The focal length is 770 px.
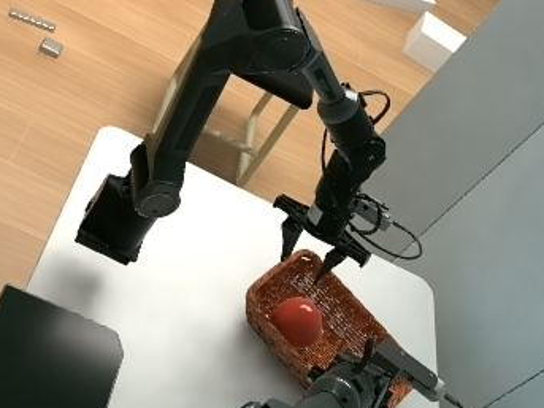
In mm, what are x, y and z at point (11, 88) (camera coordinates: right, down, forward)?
(-808, -359, 2327)

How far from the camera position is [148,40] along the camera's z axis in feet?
9.226

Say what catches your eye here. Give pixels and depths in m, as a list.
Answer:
- stool (300,89): 2.291 m

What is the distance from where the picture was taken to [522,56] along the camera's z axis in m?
1.569

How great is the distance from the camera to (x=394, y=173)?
73.72 inches

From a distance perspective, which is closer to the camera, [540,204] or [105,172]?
[105,172]

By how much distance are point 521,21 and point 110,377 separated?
110.7 centimetres

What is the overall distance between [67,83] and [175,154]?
1.601 meters

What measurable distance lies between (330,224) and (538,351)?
0.476 m

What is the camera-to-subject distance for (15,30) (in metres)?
2.485

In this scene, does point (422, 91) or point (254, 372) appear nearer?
point (254, 372)

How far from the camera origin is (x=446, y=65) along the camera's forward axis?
181.7 cm

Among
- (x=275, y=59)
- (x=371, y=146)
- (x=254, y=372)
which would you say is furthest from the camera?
(x=254, y=372)

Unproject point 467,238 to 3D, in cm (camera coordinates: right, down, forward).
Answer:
(38.4, 6.7, 155.9)

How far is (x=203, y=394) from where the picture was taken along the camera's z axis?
113.7 centimetres

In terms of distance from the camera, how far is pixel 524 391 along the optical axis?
4.435ft

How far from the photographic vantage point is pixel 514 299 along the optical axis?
1.417 metres

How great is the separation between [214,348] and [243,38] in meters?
0.531
